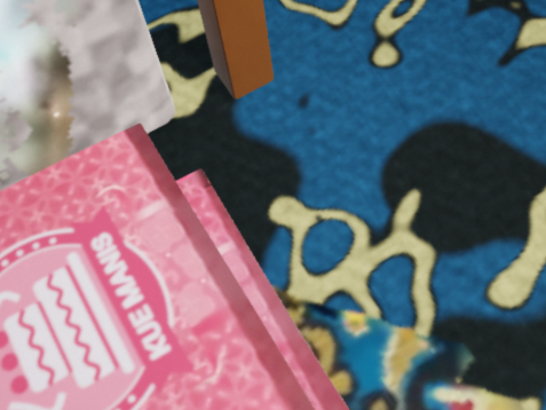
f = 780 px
Operator: Which one is closer up, the spot at <118, 116> or the spot at <181, 280>?
Robot: The spot at <181, 280>.
Operator: depth of the spot at <302, 380>
Robot: 43.4 cm.
Operator: Is the spot at <118, 399> at a shallower depth than the spot at <119, 126>?
Robot: Yes.
Operator: Is the spot at <15, 219> less than 20 cm out from the lens?
Robot: No.
Operator: What is the depth value of the spot at <176, 343>?
Robot: 37.5 cm.
Operator: Tell me how far it is between the spot at <302, 380> and the spot at <176, 343>.
Robot: 9.2 cm.
Operator: Distance between the spot at <181, 280> and the spot at <118, 116> please
Robot: 19.7 cm.
Operator: how far apart the spot at <119, 126> and the spot at <15, 219>
Robot: 16.0 cm.
